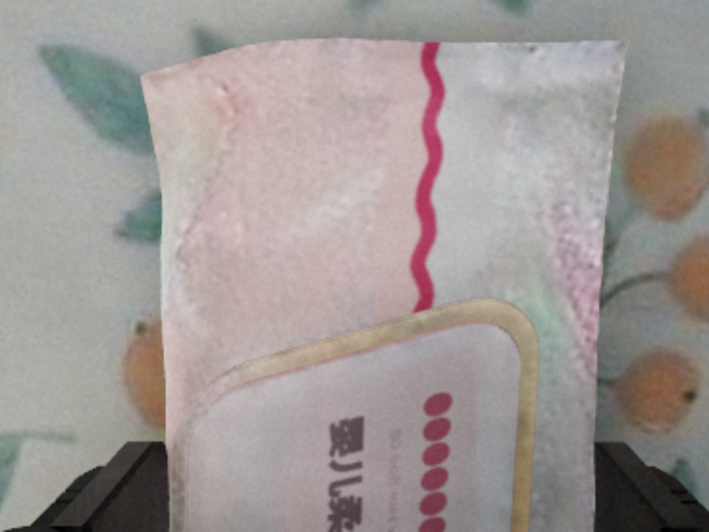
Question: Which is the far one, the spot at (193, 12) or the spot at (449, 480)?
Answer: the spot at (193, 12)

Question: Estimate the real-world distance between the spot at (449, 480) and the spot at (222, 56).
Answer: 8.7 centimetres

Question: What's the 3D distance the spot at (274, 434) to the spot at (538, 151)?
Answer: 6.9 centimetres

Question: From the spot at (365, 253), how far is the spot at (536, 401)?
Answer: 4.0 centimetres

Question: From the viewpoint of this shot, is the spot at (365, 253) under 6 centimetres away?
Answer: no

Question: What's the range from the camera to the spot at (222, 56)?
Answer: 12.8 centimetres

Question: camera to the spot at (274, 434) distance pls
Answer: 12.3 centimetres

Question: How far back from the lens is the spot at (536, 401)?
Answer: 12.2 centimetres

